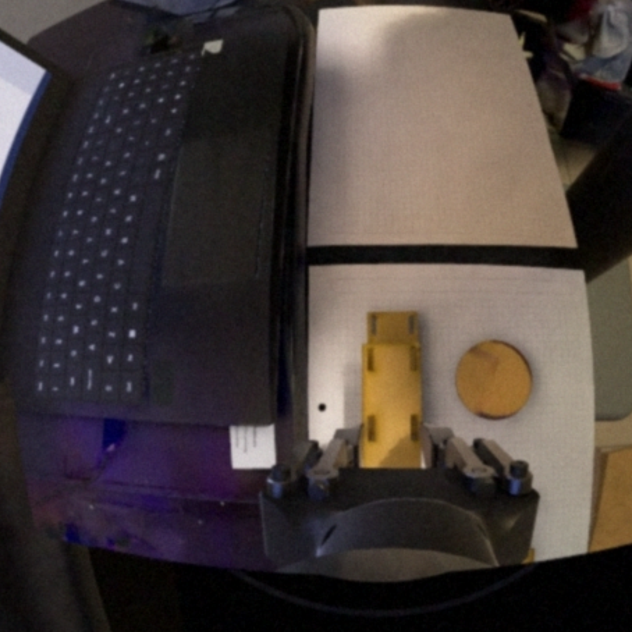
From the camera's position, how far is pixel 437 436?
17.9 centimetres

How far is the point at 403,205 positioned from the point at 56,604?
1.028ft

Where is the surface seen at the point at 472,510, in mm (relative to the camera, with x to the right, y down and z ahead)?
(46, 57, 103)

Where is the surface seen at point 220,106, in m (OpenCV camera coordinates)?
(-0.084, -0.180, 0.311)

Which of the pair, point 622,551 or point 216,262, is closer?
point 622,551

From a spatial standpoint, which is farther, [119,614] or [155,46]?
[155,46]

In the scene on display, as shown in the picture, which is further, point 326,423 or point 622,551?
point 326,423

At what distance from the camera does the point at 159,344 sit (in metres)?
0.268

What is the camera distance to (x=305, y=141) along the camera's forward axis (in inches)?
12.70

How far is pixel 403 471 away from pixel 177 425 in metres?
0.184

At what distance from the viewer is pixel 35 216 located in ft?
1.022

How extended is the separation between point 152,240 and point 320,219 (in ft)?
0.422

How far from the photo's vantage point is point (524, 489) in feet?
0.346

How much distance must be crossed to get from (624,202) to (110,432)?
0.522 metres

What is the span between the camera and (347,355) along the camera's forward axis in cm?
27.9

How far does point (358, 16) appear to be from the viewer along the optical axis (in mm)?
362

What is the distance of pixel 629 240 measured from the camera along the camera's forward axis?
1.215ft
